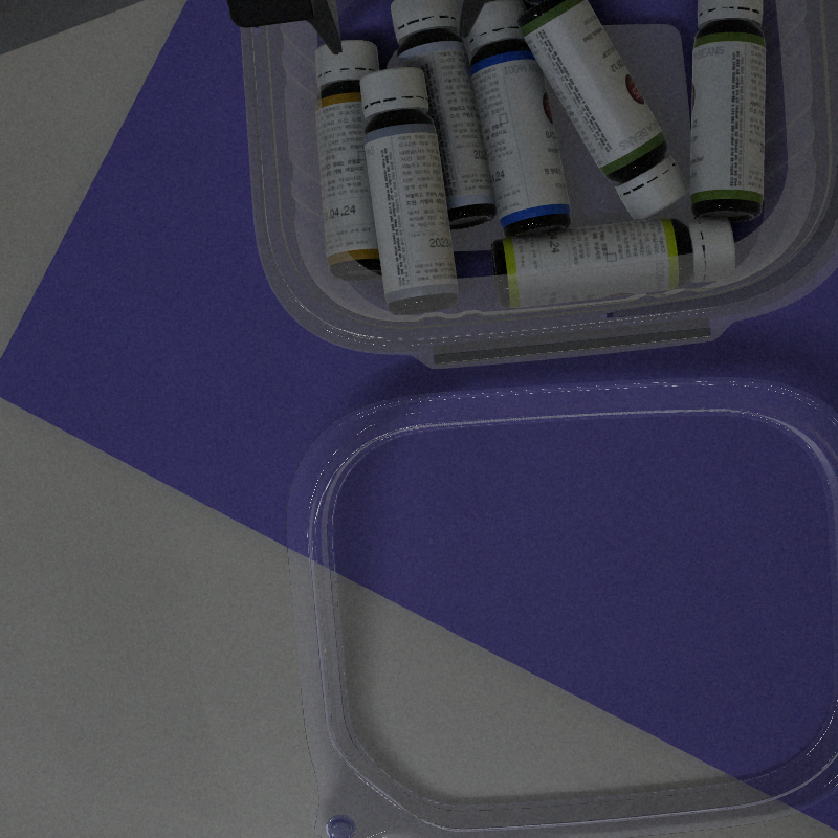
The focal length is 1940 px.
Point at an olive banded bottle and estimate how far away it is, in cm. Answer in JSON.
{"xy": [596, 81], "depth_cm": 63.2}
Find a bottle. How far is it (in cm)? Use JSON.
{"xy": [418, 221], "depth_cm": 62.4}
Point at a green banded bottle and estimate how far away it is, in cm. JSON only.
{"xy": [733, 60], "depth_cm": 63.9}
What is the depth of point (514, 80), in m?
0.643
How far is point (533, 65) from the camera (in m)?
0.646
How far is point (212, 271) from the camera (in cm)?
66.9
